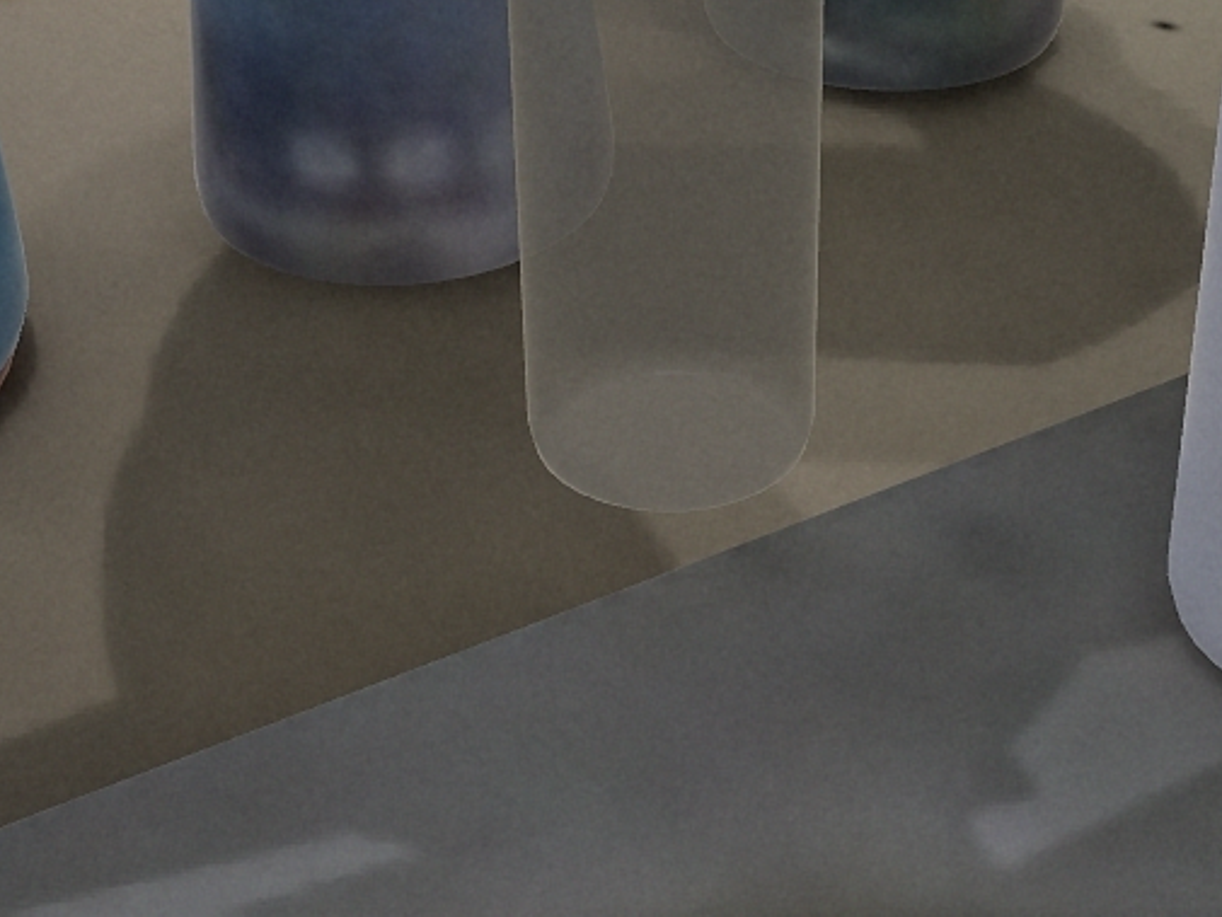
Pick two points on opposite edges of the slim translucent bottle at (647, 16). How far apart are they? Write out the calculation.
Actual size ~ 2.6 cm
Opposite edges: (508, 16), (822, 16)
Apparent size = 822 - 508 = 314 px
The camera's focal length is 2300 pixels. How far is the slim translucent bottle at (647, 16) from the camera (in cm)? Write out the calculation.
Distance = focal length * actual size / apparent size = 2300 * 2.6 / 314 = 19.0 cm
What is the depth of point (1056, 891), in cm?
19.3
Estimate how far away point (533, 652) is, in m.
0.22
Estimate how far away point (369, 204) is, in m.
0.39
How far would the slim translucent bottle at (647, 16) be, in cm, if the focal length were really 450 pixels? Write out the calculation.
Distance = focal length * actual size / apparent size = 450 * 2.6 / 314 = 3.7 cm
